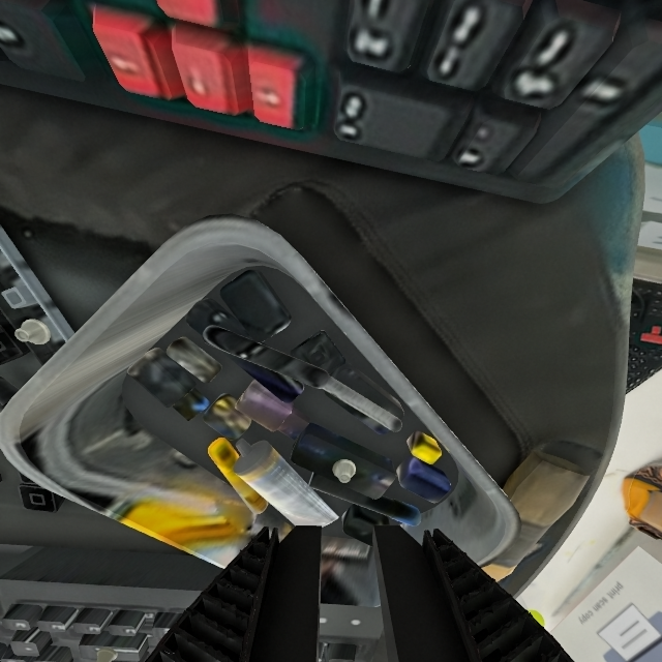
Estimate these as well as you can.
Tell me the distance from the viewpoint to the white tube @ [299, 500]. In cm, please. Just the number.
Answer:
12.1
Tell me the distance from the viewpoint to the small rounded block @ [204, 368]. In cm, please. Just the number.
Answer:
10.3
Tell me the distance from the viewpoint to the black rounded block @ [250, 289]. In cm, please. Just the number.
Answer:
9.2
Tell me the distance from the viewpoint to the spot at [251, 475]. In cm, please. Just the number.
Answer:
10.8
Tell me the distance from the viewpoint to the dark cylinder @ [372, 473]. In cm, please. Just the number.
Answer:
11.7
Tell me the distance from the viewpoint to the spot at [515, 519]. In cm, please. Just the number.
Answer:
10.1
